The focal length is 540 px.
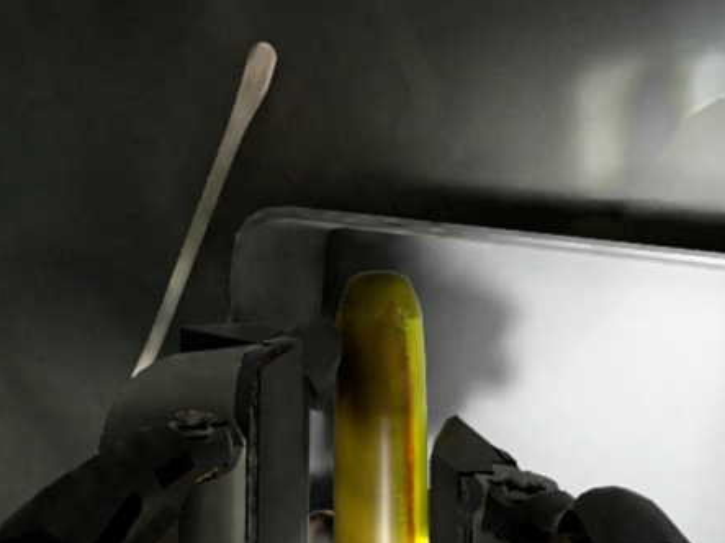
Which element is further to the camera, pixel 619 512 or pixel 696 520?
pixel 696 520

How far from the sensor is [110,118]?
0.155 meters

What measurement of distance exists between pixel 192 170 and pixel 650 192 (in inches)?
4.66

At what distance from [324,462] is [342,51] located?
0.359 feet

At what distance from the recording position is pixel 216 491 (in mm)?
67

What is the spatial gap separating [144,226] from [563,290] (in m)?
0.116

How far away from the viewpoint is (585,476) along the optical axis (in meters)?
0.135

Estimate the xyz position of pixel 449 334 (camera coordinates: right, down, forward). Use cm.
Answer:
(2.2, 1.5, 13.8)

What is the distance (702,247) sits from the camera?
0.122 metres

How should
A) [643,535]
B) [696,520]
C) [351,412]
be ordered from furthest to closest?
1. [696,520]
2. [351,412]
3. [643,535]

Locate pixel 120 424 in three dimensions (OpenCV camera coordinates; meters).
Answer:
(-0.033, 0.021, 0.078)

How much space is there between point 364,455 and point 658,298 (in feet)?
0.249

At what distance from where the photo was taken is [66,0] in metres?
0.152

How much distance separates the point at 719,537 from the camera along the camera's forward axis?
0.426ft

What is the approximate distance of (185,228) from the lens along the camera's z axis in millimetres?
155

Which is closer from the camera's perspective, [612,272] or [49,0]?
[612,272]

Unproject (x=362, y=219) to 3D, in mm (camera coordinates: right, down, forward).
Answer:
(0, -10, 100)

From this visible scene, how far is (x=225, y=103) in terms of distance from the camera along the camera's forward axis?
14.6cm

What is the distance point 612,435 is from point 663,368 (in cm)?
2.0

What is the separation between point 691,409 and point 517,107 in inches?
3.23

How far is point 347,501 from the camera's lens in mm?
108

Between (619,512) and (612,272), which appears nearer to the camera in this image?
(619,512)

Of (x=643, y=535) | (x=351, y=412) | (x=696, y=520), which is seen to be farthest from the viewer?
(x=696, y=520)
